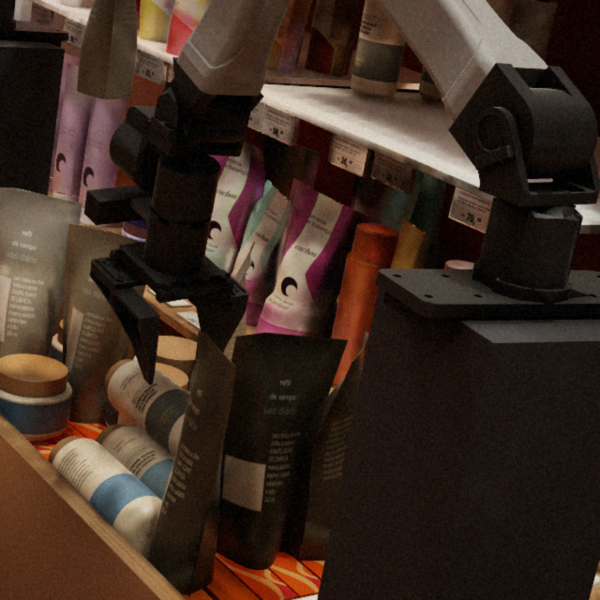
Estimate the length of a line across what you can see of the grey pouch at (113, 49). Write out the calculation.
Actual size ≈ 5.9 cm
Opposite edges: (80, 46), (136, 51)
Size in the image = sqrt((136 - 80)^2 + (51 - 46)^2) = 56 px
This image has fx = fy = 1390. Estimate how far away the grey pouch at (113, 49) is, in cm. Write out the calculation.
Depth = focal length * actual size / size in the image = 1390 * 5.9 / 56 = 146.4 cm
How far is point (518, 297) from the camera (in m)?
0.94
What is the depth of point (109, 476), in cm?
127.0
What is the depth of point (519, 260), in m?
0.93
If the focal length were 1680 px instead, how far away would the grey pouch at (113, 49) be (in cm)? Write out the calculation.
Depth = focal length * actual size / size in the image = 1680 * 5.9 / 56 = 177.0 cm
